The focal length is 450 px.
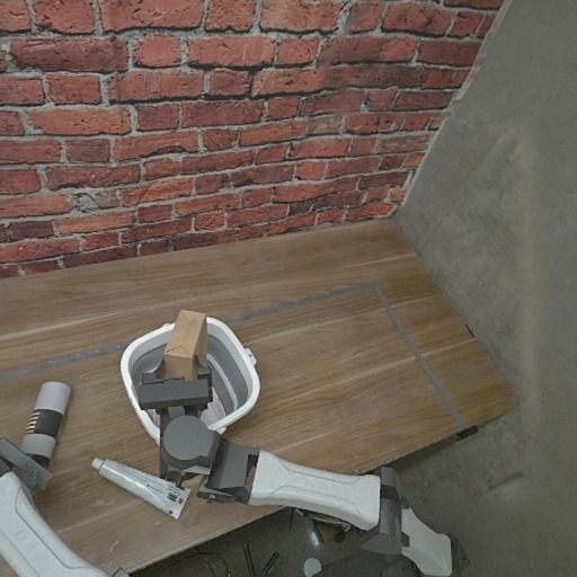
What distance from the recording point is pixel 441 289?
1.460 m

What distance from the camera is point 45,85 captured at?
2.645 feet

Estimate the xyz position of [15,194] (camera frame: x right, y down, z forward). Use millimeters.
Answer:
(-580, -200, 960)

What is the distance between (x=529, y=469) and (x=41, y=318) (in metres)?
1.366

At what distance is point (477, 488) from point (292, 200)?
110.8cm

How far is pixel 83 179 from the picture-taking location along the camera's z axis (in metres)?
0.998

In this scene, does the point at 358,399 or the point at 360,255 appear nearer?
the point at 358,399

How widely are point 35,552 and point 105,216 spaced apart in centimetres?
79.0

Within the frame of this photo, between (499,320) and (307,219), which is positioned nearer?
(499,320)

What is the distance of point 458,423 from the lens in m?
1.177

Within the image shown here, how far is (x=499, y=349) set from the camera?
4.274 ft

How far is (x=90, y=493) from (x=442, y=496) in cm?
126.3

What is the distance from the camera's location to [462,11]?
1.037m

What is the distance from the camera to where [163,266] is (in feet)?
4.138

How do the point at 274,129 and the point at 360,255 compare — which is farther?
the point at 360,255

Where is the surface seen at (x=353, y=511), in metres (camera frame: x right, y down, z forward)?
(0.089, 0.307, 0.624)

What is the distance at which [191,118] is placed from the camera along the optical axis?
3.227 feet
